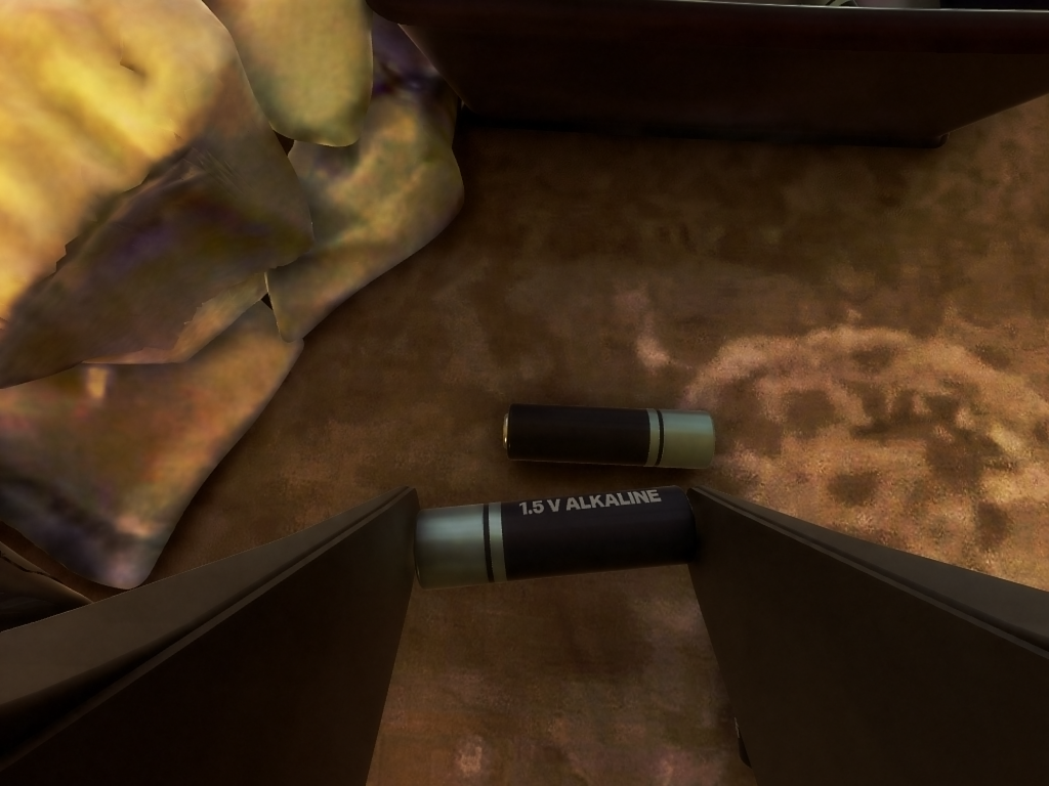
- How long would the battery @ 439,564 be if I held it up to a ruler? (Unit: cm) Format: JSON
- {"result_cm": 4.8}
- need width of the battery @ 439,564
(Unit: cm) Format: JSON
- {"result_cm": 1.4}
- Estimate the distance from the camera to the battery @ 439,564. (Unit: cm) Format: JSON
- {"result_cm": 8.8}
